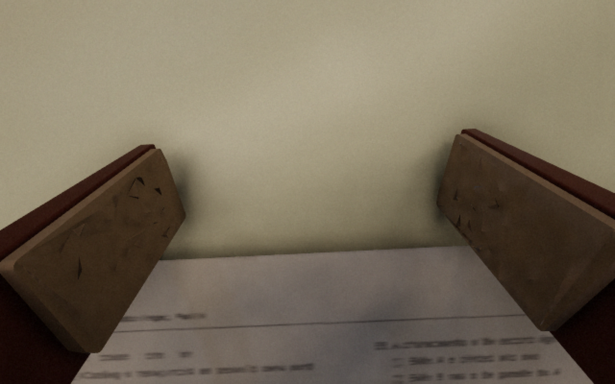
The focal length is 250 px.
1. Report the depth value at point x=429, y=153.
From where the picture was taken, point x=429, y=153 is about 7.4 centimetres away.
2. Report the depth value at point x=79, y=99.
From where the picture was taken, point x=79, y=99 is about 7.1 centimetres away.
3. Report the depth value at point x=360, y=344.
From where the picture was taken, point x=360, y=344 is about 7.4 centimetres away.
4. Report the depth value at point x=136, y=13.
From where the picture was taken, point x=136, y=13 is about 6.9 centimetres away.
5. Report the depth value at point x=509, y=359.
From where the picture was taken, point x=509, y=359 is about 7.5 centimetres away.
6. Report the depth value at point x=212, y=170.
From where the picture was taken, point x=212, y=170 is about 7.4 centimetres away.
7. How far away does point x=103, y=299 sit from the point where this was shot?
Point x=103, y=299 appears at a camera distance of 4.3 centimetres.
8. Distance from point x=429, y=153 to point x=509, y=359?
The segment joining point x=509, y=359 and point x=429, y=153 has a length of 6.8 centimetres.
